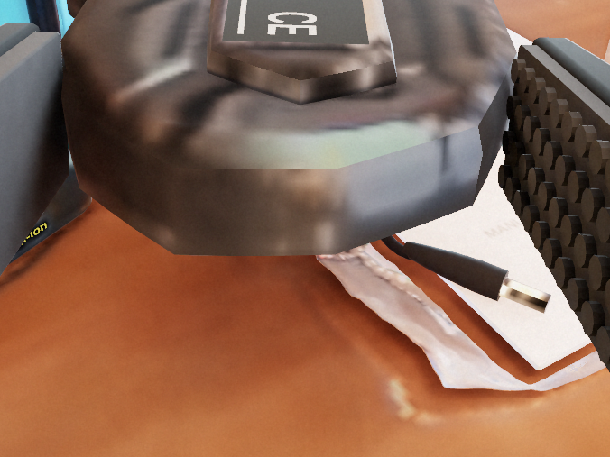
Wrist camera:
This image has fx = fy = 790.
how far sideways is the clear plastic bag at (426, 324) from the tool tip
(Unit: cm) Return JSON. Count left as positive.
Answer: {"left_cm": -3.9}
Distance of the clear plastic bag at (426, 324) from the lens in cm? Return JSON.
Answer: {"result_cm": 22.3}
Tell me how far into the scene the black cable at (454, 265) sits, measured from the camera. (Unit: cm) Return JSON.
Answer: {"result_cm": 22.7}
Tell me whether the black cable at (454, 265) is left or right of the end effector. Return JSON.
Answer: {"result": "right"}
